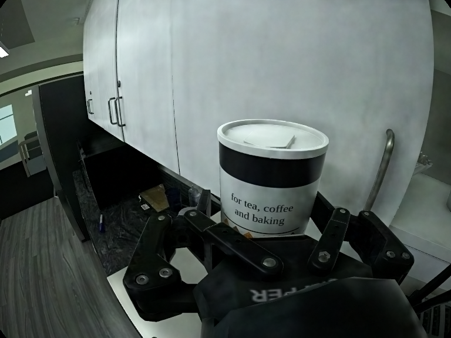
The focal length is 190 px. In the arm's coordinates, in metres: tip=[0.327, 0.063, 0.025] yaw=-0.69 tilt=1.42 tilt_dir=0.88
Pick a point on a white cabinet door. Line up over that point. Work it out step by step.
White cabinet door: at (155, 114)
Going straight down, the gripper lands at: (249, 266)
Gap right in the picture ≈ -0.204 m
Gap up in the picture ≈ 0.293 m
Picture right, in the arm's axes = (cos(yaw), sin(yaw)) = (cos(-0.69), sin(-0.69)) = (0.771, -0.637)
Picture up, in the arm's axes = (-sin(yaw), cos(yaw)) = (0.637, 0.771)
Move = gap right × picture right + gap up × picture up = -0.204 × (0.771, -0.637) + 0.293 × (0.637, 0.771) = (0.029, 0.356) m
Target = tip + move = (0.327, 0.063) + (0.029, 0.356) = (0.356, 0.419) m
Length of the move = √(0.029² + 0.356²) = 0.357 m
Lined up before moving (within 0.02 m)? 0.357 ≥ 0.02, so no
